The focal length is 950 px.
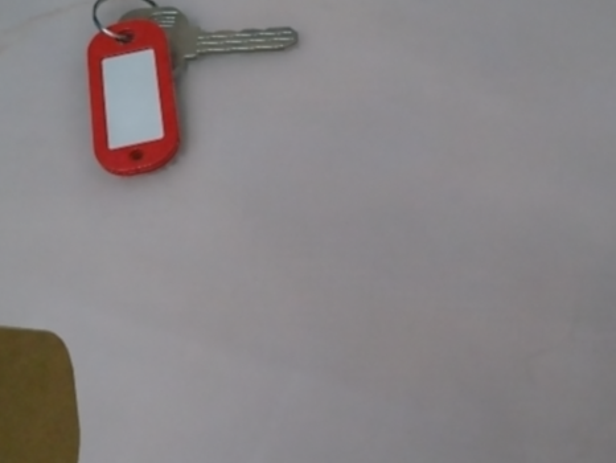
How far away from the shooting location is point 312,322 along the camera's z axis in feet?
0.689

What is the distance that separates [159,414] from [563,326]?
0.088 metres

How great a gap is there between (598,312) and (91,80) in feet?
0.468

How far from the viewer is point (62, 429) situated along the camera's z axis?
9.5cm

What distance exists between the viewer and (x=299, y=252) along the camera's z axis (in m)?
0.221

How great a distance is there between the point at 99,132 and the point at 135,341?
6.0cm

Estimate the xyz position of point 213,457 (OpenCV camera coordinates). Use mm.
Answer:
(-19, 46, 196)

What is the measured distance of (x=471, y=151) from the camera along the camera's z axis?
0.755ft

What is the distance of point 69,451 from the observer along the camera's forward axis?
0.318 ft

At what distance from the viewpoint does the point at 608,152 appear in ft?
0.733

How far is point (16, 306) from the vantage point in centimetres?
22.5

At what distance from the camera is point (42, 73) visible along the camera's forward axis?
0.269m

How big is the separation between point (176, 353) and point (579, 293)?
3.50 inches

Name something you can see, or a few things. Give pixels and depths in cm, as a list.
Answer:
- red tagged key [147,89]: 25.3 cm

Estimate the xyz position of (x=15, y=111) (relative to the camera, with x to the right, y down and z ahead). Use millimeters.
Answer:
(-77, -32, 262)
